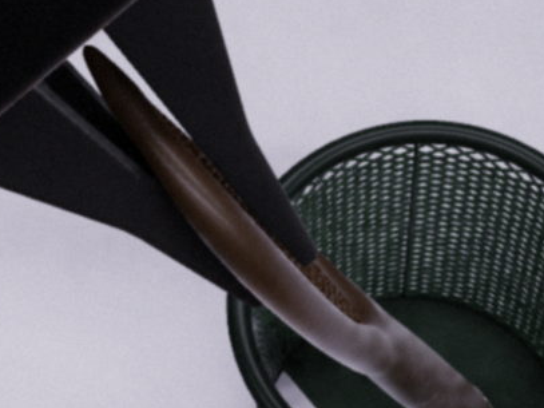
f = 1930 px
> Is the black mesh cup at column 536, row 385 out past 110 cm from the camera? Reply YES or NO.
NO
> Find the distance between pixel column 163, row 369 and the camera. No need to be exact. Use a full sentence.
By my estimate, pixel column 163, row 369 is 52 cm from the camera.
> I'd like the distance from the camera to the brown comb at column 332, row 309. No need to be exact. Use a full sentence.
Relative to the camera, the brown comb at column 332, row 309 sits at a depth of 33 cm.
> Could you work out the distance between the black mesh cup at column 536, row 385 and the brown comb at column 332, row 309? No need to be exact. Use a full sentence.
distance from the black mesh cup at column 536, row 385 to the brown comb at column 332, row 309 is roughly 20 cm
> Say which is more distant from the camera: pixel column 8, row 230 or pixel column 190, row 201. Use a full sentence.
Between pixel column 8, row 230 and pixel column 190, row 201, the greater distance from the camera belongs to pixel column 8, row 230.
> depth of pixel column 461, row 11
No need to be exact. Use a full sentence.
By my estimate, pixel column 461, row 11 is 57 cm from the camera.
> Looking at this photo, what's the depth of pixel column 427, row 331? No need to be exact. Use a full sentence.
The depth of pixel column 427, row 331 is 53 cm.
